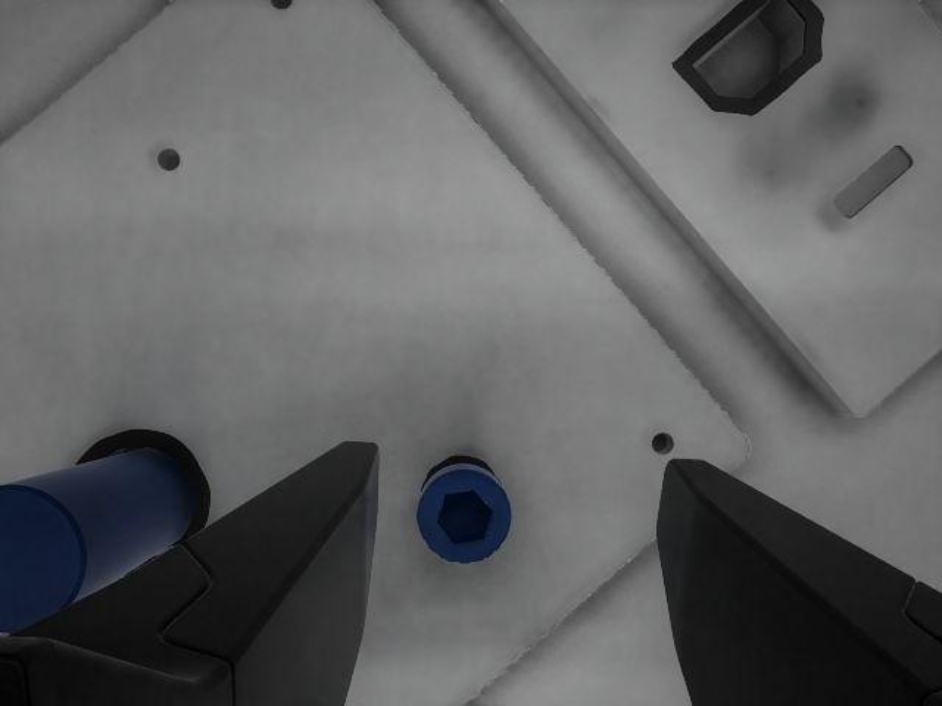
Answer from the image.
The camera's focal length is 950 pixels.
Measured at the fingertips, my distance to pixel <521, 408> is 1.4 inches.
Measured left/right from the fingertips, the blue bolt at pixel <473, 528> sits 0.2 inches left.
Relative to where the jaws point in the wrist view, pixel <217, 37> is 1.9 inches up.
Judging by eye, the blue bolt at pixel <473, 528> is 5.2 inches from the camera.
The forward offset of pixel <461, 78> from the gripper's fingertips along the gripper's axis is 2.5 inches.
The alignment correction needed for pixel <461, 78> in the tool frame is 0.3 inches left and 1.6 inches up.
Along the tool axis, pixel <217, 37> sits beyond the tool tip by 2.2 inches.
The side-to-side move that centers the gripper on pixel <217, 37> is 1.7 inches left.
